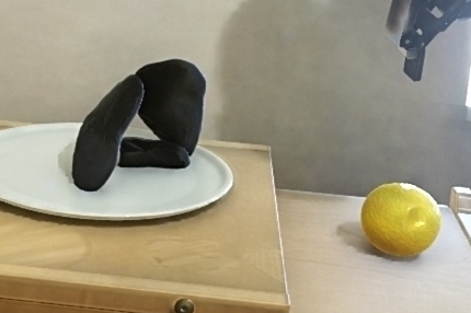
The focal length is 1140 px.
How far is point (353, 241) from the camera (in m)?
1.10
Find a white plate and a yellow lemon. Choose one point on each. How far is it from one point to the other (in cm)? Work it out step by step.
White plate: at (37, 178), depth ≈ 107.7 cm
Yellow lemon: at (395, 215), depth ≈ 103.9 cm
Gap across the image ≈ 33.0 cm
Depth gap = 107.7 - 103.9 = 3.8 cm
Distance = √(gap across the image² + depth gap²) = √(33.0² + 3.8²) = 33.2 cm
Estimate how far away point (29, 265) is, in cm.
90.1
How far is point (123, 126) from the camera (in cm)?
106.1
